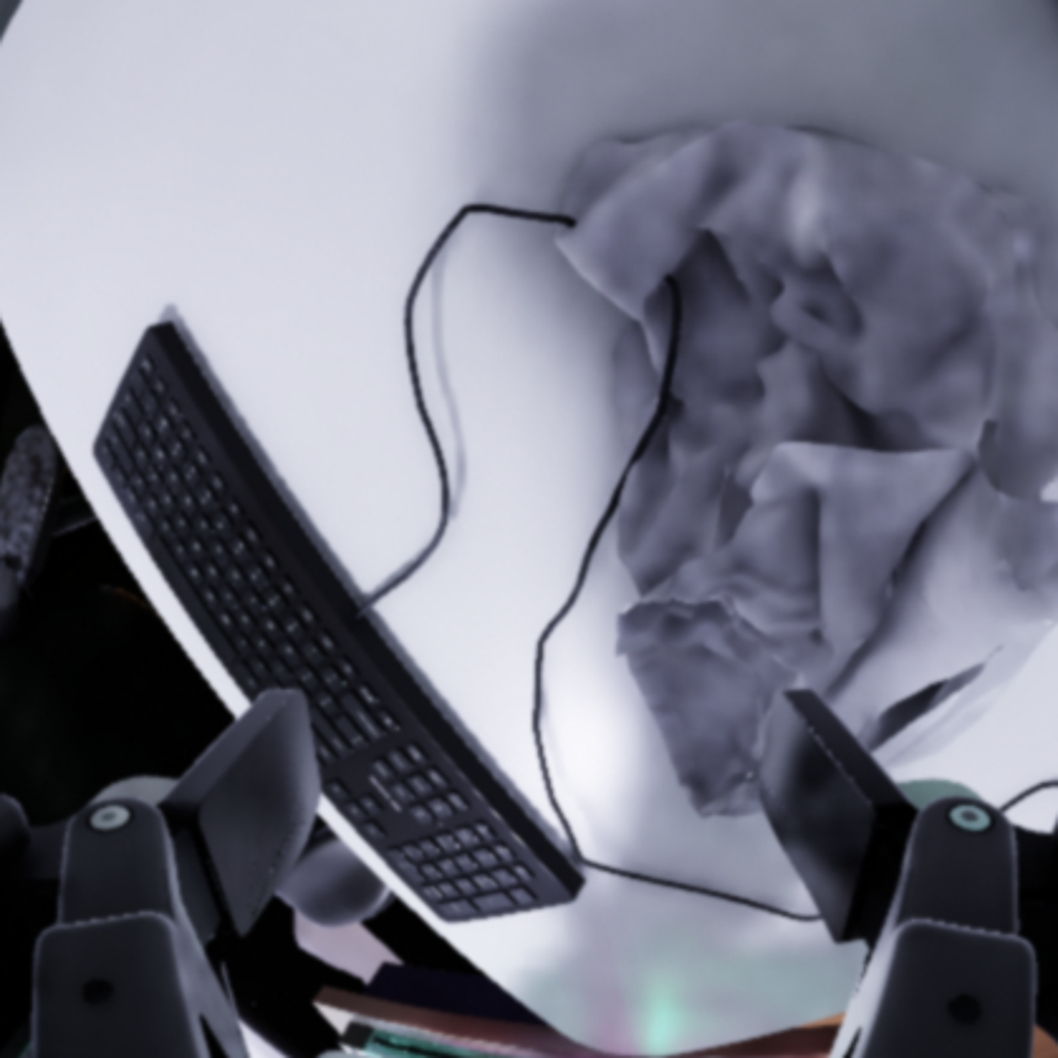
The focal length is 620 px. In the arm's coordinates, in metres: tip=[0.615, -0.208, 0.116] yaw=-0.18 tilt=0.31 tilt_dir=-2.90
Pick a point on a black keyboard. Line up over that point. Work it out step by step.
Black keyboard: at (167, 483)
Where the gripper would land: (648, 528)
Offset right in the image ≈ -0.310 m
Offset up in the image ≈ -0.007 m (measured parallel to the ground, though from here the point appears above the landing spot)
Image right, in the arm's axes = (cos(yaw), sin(yaw)) = (cos(-0.18), sin(-0.18)) = (0.984, -0.179)
Image up, in the arm's axes = (-sin(yaw), cos(yaw)) = (0.179, 0.984)
Move = offset right * image right + offset up * image up = -0.310 * (0.984, -0.179) + (-0.007) * (0.179, 0.984) = (-0.306, 0.049) m
Goal = tip + move = (0.615, -0.208) + (-0.306, 0.049) = (0.309, -0.159) m
Distance to move = sqrt((-0.306)^2 + 0.049^2) = 0.310 m
Lined up to begin with (within 0.02 m)? 0.310 >= 0.02, so no
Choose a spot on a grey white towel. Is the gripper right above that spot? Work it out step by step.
Grey white towel: at (943, 549)
Where the gripper would land: (648, 528)
Offset right in the image ≈ 0.093 m
Offset up in the image ≈ 0.015 m (measured parallel to the ground, though from here the point appears below the landing spot)
Image right, in the arm's axes = (cos(yaw), sin(yaw)) = (cos(-0.18), sin(-0.18)) = (0.984, -0.179)
Image up, in the arm's axes = (-sin(yaw), cos(yaw)) = (0.179, 0.984)
Move = offset right * image right + offset up * image up = 0.093 * (0.984, -0.179) + 0.015 * (0.179, 0.984) = (0.094, -0.002) m
Goal = tip + move = (0.615, -0.208) + (0.094, -0.002) = (0.709, -0.210) m
Distance to move = sqrt(0.094^2 + (-0.002)^2) = 0.094 m
Lined up (within 0.02 m)? 0.094 >= 0.02, so no
